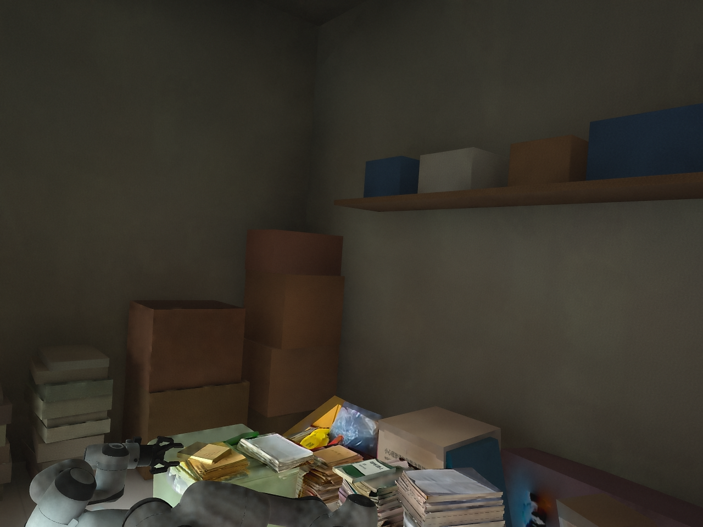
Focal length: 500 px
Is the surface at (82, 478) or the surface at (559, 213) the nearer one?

The surface at (82, 478).

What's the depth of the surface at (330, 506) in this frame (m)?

2.10 m.

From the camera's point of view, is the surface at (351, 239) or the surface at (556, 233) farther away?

The surface at (351, 239).

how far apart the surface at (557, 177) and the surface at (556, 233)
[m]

0.40 m.

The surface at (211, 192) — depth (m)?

3.24 m.

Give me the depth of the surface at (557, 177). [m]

1.85 m.

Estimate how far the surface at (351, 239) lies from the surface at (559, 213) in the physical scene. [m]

1.43 m.

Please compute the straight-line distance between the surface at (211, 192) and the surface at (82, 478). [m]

2.20 m.

